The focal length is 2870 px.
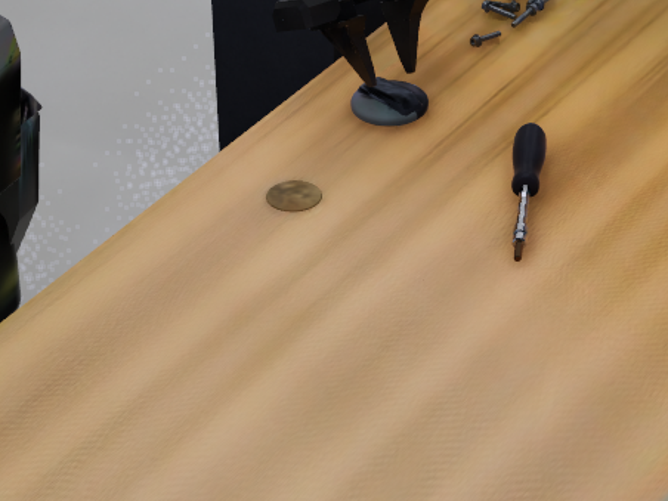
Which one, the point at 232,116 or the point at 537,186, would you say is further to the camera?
the point at 232,116

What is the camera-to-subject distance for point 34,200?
301.1cm

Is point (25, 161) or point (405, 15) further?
point (25, 161)

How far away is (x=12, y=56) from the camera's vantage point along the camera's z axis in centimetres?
284.0

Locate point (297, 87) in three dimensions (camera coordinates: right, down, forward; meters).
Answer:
(-0.038, -0.169, 2.977)

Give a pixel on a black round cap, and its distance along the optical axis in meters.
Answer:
[401,110], 2.679 meters

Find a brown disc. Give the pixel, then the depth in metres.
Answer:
(288, 201), 2.577 metres

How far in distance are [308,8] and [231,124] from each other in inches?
17.97

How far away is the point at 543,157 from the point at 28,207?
0.650 metres

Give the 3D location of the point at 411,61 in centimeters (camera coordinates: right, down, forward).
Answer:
(7.3, -17.8, 269.3)

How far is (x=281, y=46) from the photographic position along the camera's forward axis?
2.958 m

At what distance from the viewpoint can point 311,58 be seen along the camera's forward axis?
2.948 meters

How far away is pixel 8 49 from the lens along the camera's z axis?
9.295 feet

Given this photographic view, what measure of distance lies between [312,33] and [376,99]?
0.253 meters

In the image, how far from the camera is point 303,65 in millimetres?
2958

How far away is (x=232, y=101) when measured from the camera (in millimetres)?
3026

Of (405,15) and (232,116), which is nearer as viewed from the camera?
(405,15)

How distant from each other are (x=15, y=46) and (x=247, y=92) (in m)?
0.283

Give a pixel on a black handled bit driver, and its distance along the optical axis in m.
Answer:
(529, 135), 2.609 m

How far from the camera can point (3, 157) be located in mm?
2897
